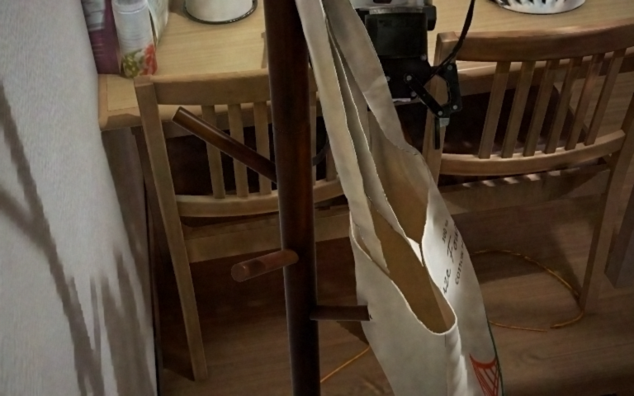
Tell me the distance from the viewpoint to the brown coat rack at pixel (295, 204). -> 0.92 m
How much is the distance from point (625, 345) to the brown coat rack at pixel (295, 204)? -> 1.46 m
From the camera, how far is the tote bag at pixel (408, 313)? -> 0.85 m
